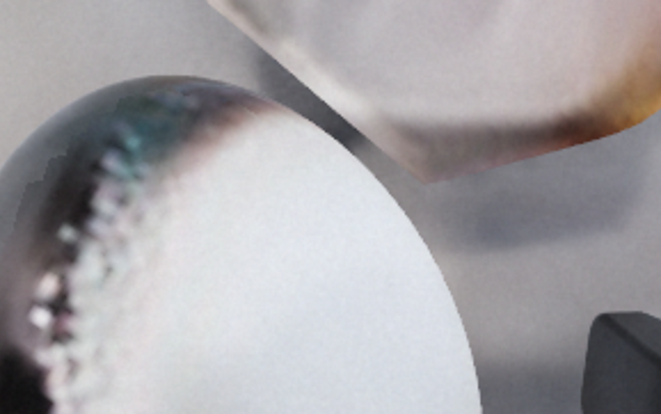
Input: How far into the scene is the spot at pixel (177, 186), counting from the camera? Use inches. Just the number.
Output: 3.7
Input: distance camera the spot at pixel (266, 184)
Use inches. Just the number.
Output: 3.8
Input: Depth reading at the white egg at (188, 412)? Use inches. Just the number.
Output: 3.4
